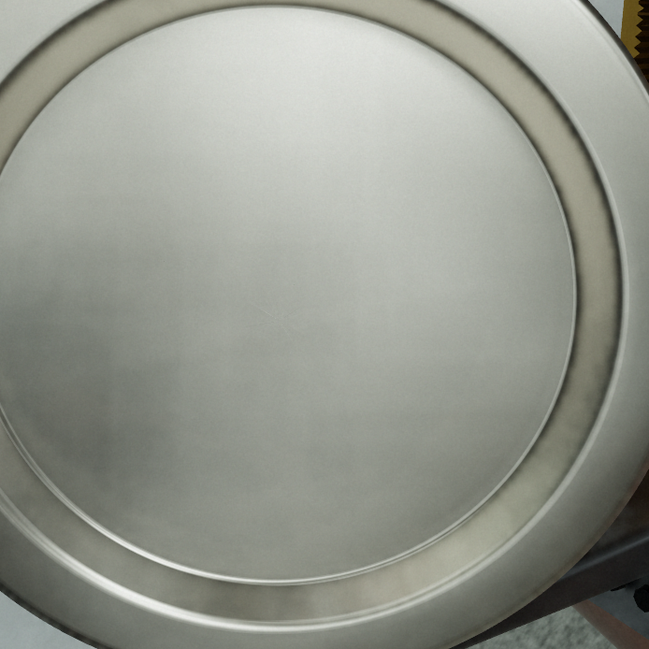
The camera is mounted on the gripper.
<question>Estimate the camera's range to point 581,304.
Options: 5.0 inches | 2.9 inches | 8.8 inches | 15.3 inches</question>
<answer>2.9 inches</answer>
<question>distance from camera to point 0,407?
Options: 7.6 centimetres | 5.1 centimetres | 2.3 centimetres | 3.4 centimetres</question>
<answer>7.6 centimetres</answer>
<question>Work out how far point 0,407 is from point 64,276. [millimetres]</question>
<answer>13 millimetres</answer>
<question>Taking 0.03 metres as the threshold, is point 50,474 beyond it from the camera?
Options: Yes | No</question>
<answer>Yes</answer>
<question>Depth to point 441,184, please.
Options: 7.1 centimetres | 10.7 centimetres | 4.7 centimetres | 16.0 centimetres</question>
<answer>7.1 centimetres</answer>
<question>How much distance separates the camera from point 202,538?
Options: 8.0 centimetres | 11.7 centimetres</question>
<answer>8.0 centimetres</answer>
